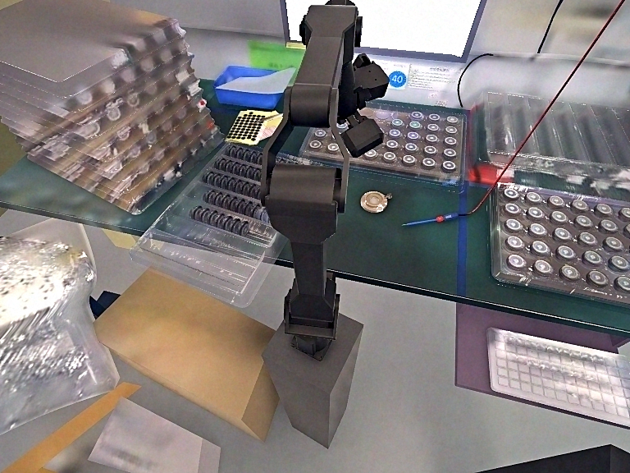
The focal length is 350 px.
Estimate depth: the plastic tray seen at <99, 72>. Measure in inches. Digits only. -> 25.9
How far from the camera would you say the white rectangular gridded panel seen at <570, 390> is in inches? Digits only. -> 25.2
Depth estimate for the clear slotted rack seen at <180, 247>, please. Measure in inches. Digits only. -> 29.9
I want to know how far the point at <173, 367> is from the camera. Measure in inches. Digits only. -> 37.1
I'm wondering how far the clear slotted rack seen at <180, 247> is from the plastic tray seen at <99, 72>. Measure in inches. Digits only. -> 14.4
